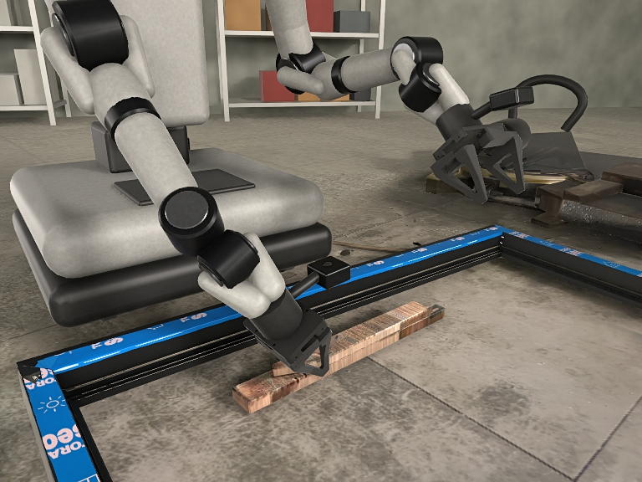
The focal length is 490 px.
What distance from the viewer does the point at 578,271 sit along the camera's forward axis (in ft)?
3.02

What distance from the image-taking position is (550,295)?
89.2 cm

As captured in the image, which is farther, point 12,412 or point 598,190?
point 598,190

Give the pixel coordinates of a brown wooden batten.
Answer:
(394, 323)

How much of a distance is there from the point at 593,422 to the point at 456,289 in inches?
14.16

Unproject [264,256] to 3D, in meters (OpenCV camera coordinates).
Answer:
(-0.065, 0.018, 0.567)

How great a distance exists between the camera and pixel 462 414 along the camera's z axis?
0.59m

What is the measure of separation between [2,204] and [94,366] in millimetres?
1064

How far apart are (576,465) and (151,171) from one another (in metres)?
0.56

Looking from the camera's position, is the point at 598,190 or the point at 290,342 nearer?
the point at 290,342

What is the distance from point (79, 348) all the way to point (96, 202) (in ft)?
0.87

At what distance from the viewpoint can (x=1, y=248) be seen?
1.08m

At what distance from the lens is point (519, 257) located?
1009 mm

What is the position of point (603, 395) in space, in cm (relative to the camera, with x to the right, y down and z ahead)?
(36.3, 19.8, 63.1)

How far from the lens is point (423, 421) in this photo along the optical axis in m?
0.58

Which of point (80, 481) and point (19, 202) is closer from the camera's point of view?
point (80, 481)

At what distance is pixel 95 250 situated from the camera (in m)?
0.69

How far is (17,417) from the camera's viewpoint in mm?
584
